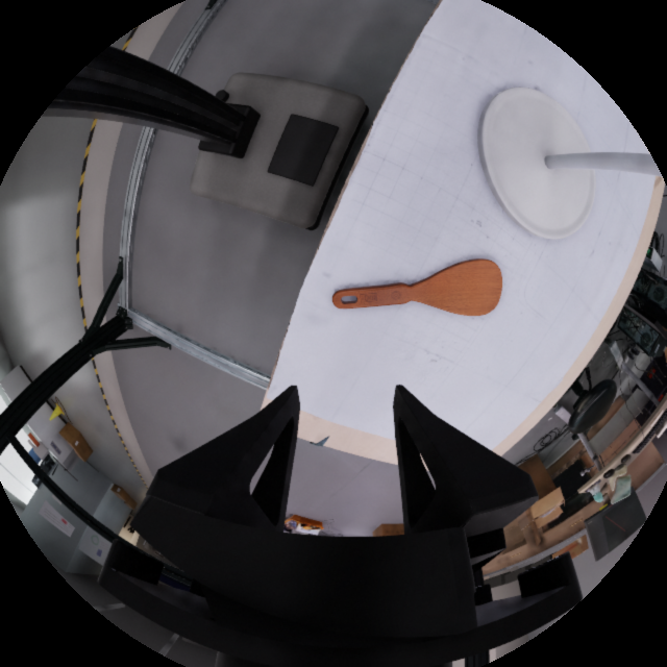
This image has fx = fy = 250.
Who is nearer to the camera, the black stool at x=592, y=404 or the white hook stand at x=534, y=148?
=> the white hook stand
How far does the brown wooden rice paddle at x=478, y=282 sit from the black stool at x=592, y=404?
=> 102.5 cm
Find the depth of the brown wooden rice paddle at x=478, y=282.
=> 27.5 cm
